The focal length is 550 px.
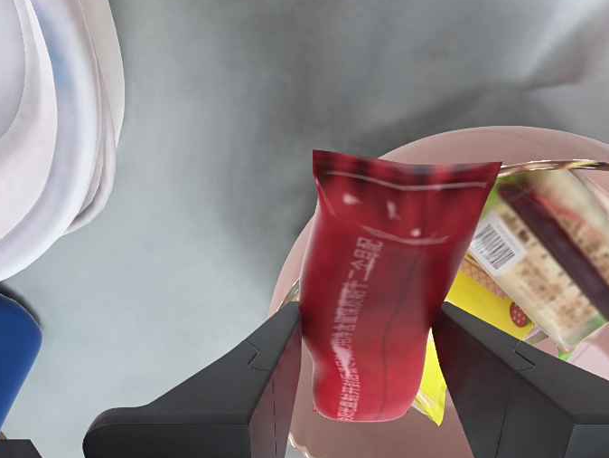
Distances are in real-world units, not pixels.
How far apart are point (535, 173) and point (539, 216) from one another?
20 mm

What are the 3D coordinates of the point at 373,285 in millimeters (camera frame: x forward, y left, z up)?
(135, -17, -14)

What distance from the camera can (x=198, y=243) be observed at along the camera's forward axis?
0.30 m

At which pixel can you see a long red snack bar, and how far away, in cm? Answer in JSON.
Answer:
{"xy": [377, 207], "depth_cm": 11.6}

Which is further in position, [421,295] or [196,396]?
[421,295]

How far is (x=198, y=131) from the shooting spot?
0.869 ft

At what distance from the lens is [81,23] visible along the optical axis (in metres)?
0.17

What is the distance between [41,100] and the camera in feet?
0.77

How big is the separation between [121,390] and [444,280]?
0.31 m

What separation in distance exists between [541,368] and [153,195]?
0.719ft

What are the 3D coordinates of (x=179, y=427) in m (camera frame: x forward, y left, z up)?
(0.093, 0.021, -0.033)

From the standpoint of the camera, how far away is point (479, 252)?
0.797 feet

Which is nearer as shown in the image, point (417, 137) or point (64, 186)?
point (64, 186)

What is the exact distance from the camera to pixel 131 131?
264 mm

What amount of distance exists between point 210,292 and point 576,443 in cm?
25.4

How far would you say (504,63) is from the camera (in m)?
0.25

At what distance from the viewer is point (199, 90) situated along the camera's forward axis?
9.95 inches

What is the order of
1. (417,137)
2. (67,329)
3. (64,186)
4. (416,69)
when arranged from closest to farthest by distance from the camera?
1. (64,186)
2. (416,69)
3. (417,137)
4. (67,329)
